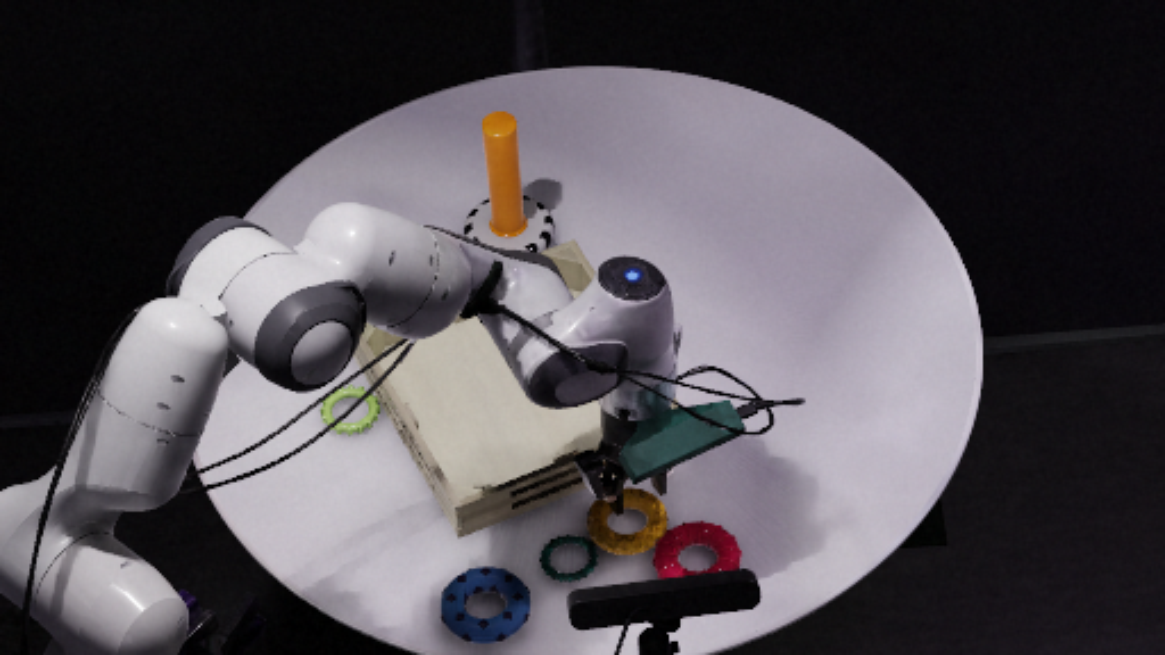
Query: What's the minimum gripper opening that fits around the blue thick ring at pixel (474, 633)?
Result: The span of the blue thick ring at pixel (474, 633) from edge to edge is 0.3 feet.
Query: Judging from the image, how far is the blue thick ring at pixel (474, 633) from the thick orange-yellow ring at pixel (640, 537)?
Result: Taking depth into account, the blue thick ring at pixel (474, 633) and the thick orange-yellow ring at pixel (640, 537) are 0.7 feet apart.
